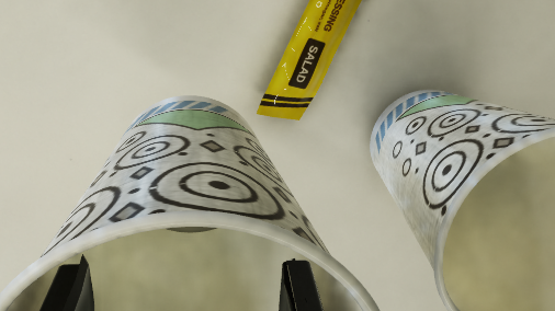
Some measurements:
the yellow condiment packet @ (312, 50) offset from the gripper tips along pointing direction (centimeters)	13.6
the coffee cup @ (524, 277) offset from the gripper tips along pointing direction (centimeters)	6.2
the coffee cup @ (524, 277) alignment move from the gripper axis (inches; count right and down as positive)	(5.5, 2.0)
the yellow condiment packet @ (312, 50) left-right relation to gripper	right
